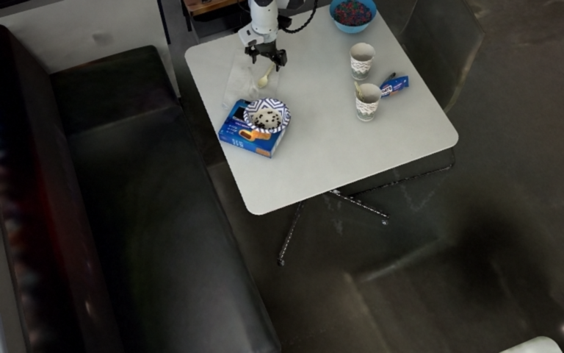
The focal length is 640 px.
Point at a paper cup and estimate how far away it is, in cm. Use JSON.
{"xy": [360, 54], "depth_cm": 229.0}
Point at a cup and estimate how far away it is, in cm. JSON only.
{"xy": [370, 106], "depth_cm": 213.0}
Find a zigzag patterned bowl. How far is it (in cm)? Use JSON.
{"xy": [273, 104], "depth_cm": 218.4}
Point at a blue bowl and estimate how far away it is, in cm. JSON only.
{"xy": [371, 6], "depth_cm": 243.0}
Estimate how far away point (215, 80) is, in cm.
233.0
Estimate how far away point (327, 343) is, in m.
2.577
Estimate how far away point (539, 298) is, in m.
2.658
